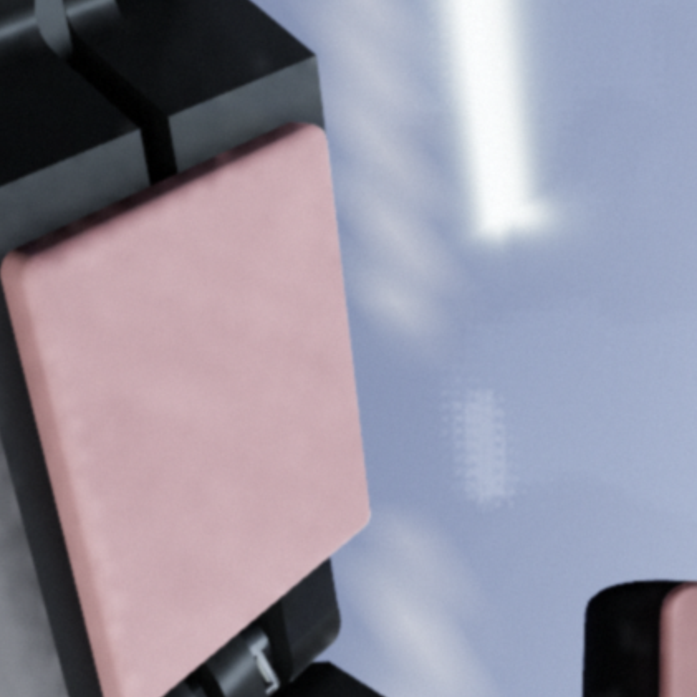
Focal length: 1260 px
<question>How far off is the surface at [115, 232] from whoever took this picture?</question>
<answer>I'd estimate 6.4 centimeters.</answer>
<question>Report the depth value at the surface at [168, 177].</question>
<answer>Looks like 6.9 centimeters.</answer>
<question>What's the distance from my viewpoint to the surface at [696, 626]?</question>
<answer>Looks like 10.3 centimeters.</answer>
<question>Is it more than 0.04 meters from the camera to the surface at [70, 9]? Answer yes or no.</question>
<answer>yes</answer>
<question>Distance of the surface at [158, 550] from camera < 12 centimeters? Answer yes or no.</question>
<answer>yes</answer>
